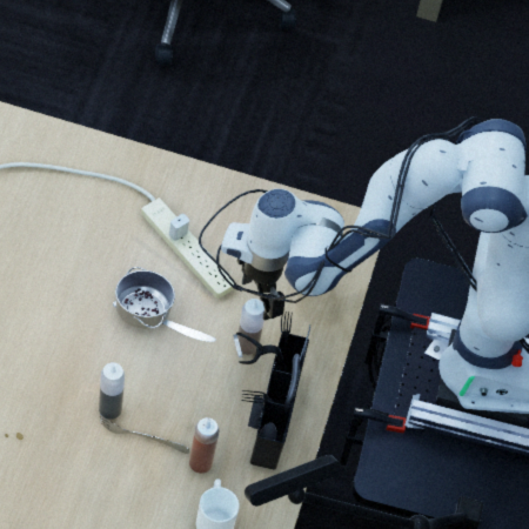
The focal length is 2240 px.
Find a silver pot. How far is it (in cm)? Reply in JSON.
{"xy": [127, 313], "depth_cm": 459.0}
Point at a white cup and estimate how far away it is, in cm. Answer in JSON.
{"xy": [218, 506], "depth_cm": 439.4}
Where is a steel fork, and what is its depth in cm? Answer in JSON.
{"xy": [166, 442], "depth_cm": 447.7}
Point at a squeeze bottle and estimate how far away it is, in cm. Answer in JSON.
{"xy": [202, 461], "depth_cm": 440.9}
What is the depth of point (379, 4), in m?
6.141
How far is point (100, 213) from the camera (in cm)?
478.7
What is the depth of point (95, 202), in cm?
480.1
